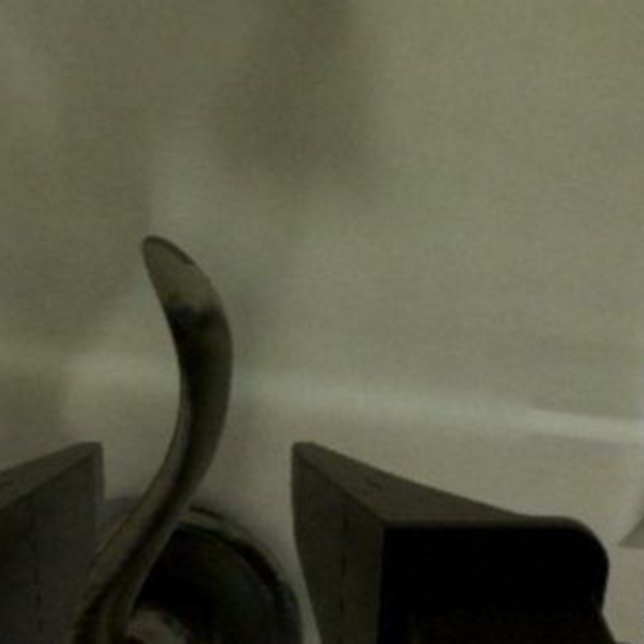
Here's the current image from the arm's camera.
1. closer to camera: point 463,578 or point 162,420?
Point 463,578
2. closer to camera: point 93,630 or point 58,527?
Point 58,527
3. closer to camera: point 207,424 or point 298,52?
Point 207,424
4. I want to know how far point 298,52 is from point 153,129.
3.9 cm
